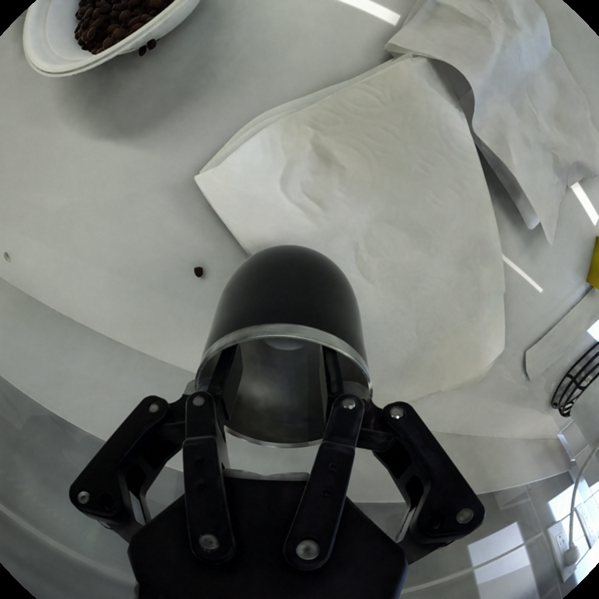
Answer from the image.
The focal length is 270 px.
Depth to pixel <53, 441>, please. In centimeters, please.

13.3

how much farther is the black paper towel holder at <577, 385> compared to the white bowl at <159, 29>
In centimeters, please.

17.0

Find which of pixel <258, 229> and the white paper strip at <548, 348> lies farther from the camera.

white paper strip at <548, 348>

Tell me which of pixel <362, 457> and pixel <426, 53> sits nearer to the lens.

pixel <426, 53>

distance from camera to pixel <279, 452> (centimeters)?

22.8

